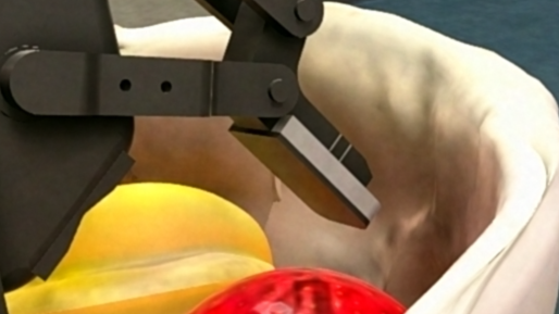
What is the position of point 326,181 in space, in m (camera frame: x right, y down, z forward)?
(0.011, 0.006, 0.201)

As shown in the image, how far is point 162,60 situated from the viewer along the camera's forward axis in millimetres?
168

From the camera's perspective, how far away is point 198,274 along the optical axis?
0.237m

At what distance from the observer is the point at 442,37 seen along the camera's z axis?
22.6cm

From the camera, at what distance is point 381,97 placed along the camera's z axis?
236 mm

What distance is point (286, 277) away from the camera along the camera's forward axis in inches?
8.11

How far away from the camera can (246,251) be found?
26.2cm

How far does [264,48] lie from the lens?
0.632ft

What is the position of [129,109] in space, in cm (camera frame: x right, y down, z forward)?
(-3.0, -0.9, 16.5)

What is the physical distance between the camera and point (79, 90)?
15.6cm

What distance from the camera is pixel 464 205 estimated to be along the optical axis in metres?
0.209

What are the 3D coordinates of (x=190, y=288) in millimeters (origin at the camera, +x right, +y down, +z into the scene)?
(-25, 37, 234)
